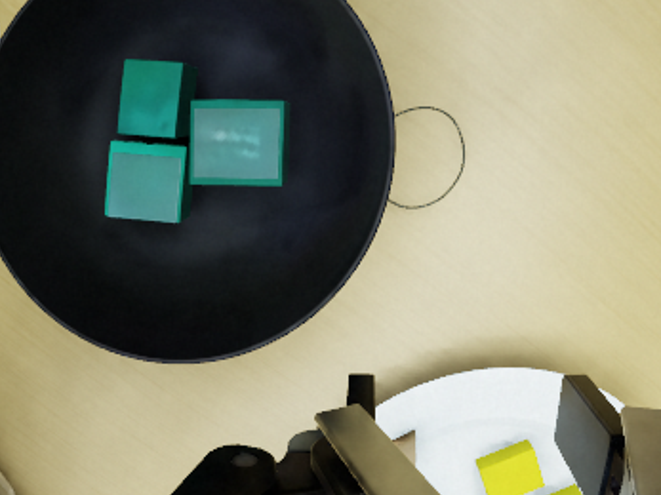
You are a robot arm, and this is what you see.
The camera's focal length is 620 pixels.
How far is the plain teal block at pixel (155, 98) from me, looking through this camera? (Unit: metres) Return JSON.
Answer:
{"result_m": 0.248}
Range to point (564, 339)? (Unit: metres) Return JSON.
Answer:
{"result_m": 0.311}
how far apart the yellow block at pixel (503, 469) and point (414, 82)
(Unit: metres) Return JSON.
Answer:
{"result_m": 0.204}
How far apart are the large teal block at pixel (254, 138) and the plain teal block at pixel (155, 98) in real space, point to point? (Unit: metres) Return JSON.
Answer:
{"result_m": 0.045}
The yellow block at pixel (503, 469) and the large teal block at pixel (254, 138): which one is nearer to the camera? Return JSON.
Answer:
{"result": "large teal block"}
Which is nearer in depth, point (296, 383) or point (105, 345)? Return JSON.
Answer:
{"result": "point (105, 345)"}
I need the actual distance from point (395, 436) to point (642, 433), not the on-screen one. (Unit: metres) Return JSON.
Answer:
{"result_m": 0.213}
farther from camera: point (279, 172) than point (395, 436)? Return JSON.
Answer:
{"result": false}
